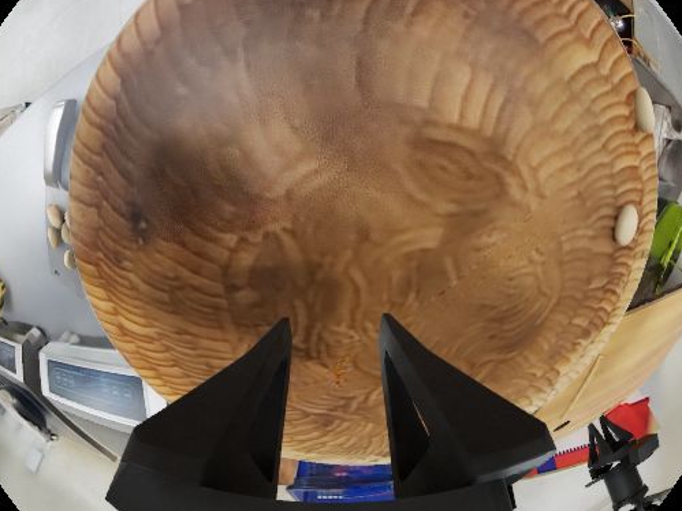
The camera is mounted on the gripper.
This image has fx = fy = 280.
In terms of distance to the camera, which is greater: point <168, 358> or the small pale oval food at pixel <621, 231>? point <168, 358>
Along the optical axis, what's the offset from point <416, 387> to point <258, 70>? about 0.035 m
How far are the small pale oval food at pixel <621, 231> and point <416, 387> from each other? about 0.191 m
From the camera's point of view, which is nearer: point <566, 283> or point <364, 22>? point <364, 22>
